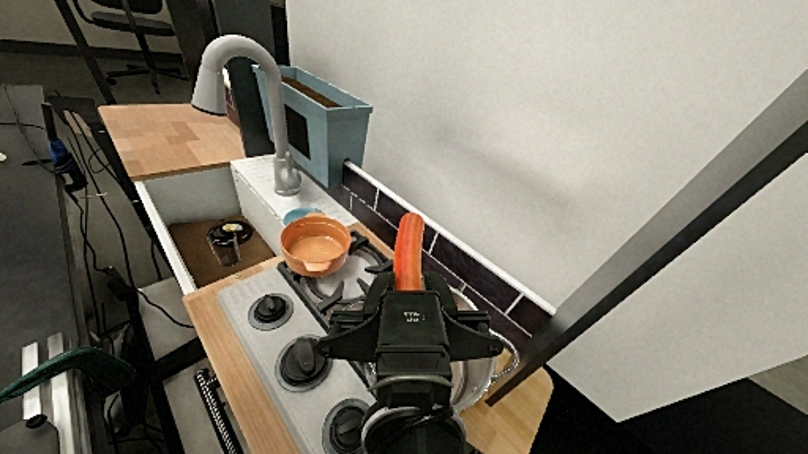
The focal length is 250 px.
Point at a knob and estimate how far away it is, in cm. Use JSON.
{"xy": [302, 361], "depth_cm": 24.6}
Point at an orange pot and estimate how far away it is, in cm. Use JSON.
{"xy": [305, 253], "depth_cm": 35.2}
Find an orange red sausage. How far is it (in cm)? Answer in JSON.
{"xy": [403, 259], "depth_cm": 20.9}
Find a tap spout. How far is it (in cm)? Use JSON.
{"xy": [216, 49], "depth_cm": 31.4}
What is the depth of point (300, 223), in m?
0.36
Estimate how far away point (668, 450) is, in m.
0.46
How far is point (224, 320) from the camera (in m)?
0.30
